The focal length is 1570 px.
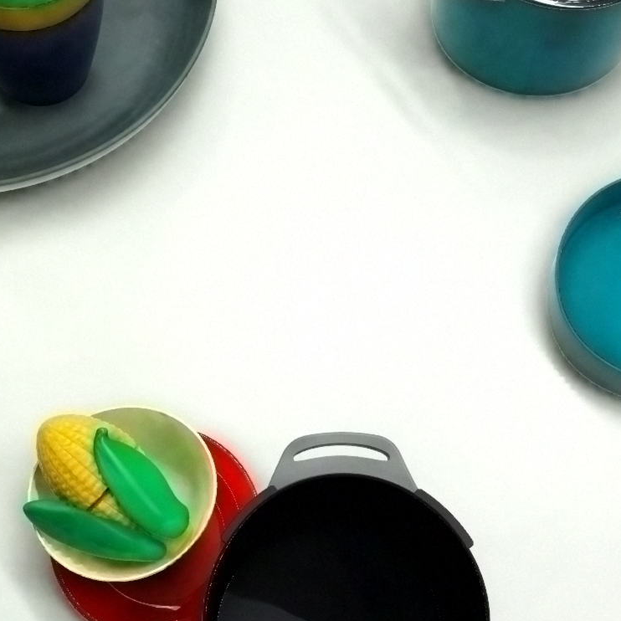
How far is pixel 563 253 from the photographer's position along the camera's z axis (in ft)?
2.546

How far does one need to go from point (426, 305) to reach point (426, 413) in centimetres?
5.7

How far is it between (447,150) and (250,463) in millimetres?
197

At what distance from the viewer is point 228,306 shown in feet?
2.500

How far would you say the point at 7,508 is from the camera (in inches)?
28.08

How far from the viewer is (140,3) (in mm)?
829

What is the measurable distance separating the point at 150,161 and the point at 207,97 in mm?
48

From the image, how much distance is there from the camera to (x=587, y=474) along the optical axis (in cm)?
73.2

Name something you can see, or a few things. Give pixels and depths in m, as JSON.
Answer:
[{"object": "amber cup", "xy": [57, 12], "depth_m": 0.713}, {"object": "dark blue cup", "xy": [44, 77], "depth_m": 0.761}]

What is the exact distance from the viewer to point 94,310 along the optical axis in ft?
2.487

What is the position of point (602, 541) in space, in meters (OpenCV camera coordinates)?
(0.134, 0.106, 0.719)

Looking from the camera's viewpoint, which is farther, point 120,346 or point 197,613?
point 120,346

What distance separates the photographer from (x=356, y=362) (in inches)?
29.60

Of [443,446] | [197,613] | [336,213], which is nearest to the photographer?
[197,613]

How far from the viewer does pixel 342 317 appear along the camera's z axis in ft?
2.500

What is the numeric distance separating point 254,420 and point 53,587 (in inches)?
4.79

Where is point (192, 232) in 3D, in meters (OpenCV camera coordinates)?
(-0.059, -0.039, 0.779)

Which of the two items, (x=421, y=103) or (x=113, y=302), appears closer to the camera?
(x=113, y=302)
